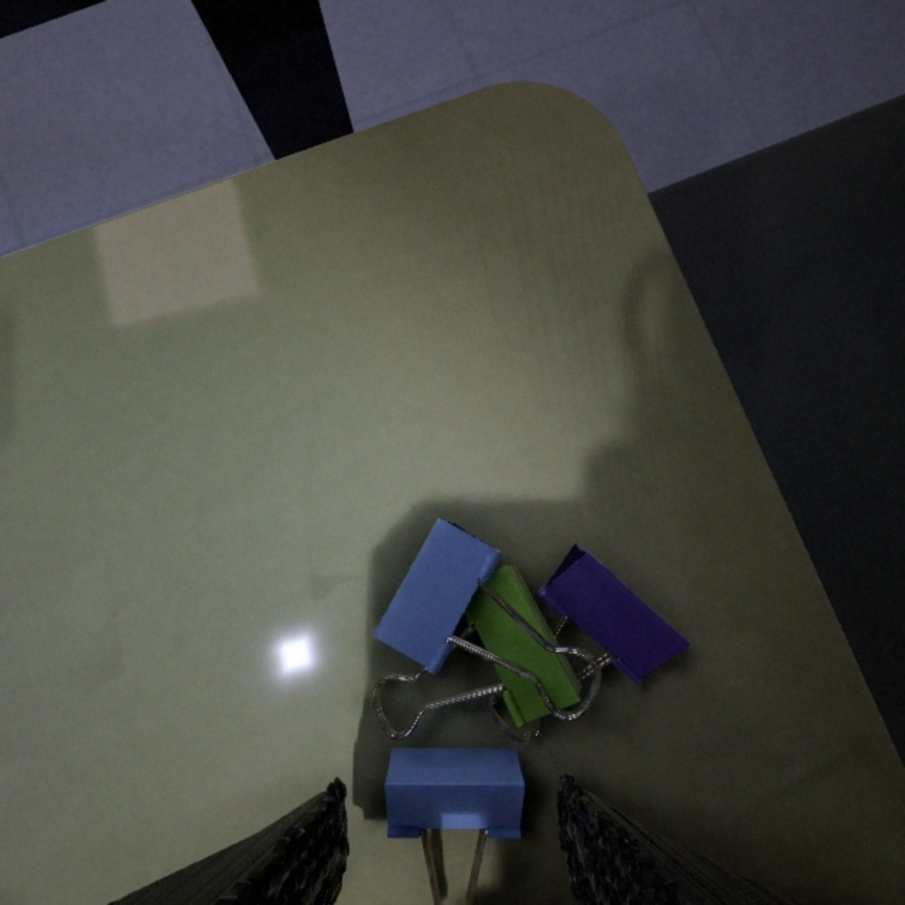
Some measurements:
### How far does the TCP still need to travel forward to reach the level of the spot at (337, 88)? Tell me briefly.
Looks like 7.0 cm.

### How far does the TCP still need to travel forward to reach the level of the spot at (297, 133)? Tell me briefly.
Looks like 8.4 cm.

### How far does the TCP still need to travel forward to reach the level of the spot at (290, 106)? Tell me briefly.
Looks like 7.0 cm.

